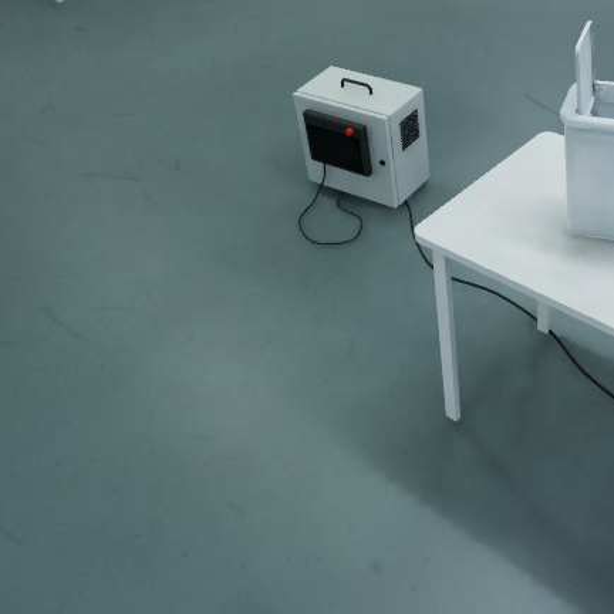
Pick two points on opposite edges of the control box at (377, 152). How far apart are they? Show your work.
True size ≈ 52.1 cm
Opposite edges: (304, 156), (427, 150)
Size in pixels = √((427 - 304)² + (156 - 150)²) = 123 px
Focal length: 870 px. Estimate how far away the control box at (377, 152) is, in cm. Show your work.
Depth = focal length · true size / size in pixels = 870 · 52.1 / 123 = 368.5 cm
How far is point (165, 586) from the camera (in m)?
2.386
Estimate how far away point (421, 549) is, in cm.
240.9
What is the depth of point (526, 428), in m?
2.695
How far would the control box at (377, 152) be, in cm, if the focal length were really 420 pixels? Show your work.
Depth = focal length · true size / size in pixels = 420 · 52.1 / 123 = 177.9 cm
